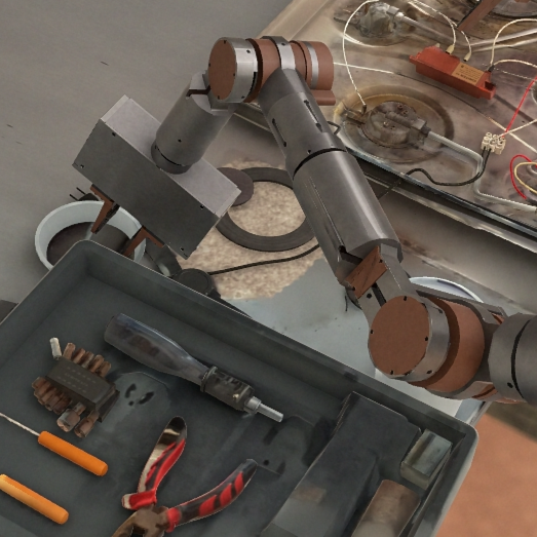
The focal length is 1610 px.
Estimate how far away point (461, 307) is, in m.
1.237
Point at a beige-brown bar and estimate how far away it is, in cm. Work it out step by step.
Position in the image: (392, 512)
Endpoints: (368, 506), (405, 526)
Size in pixels = √((405 - 368)² + (526 - 506)²) = 42 px
Real size ≈ 3.5 cm
Depth = focal length × real size / size in pixels = 1610 × 3.5 / 42 = 134.2 cm
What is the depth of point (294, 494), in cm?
138.0
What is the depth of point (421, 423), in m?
1.450
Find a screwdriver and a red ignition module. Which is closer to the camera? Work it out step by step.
Screwdriver: pixel (141, 344), depth ≈ 147.6 cm
Red ignition module: pixel (451, 72), depth ≈ 184.1 cm
Depths: 147.6 < 184.1
Answer: screwdriver
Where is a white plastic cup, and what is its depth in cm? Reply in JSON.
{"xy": [64, 219], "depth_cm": 167.1}
